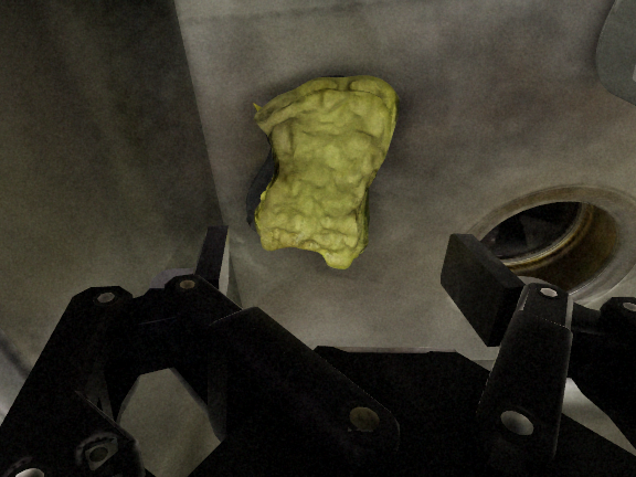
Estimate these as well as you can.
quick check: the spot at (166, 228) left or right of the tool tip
left

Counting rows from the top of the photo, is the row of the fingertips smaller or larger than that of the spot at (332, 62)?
Larger.

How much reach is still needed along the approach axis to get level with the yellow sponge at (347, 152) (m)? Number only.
0.048

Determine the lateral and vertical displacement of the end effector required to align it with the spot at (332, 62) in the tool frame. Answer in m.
0.005 right / 0.059 up

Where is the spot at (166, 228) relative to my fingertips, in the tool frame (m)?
0.080 left / 0.027 down / 0.073 forward

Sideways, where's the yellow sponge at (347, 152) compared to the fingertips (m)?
0.012 right

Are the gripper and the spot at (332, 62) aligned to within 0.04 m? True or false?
False.

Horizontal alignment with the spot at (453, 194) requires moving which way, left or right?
right

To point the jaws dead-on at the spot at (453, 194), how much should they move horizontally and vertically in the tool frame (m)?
0.080 right / 0.012 down

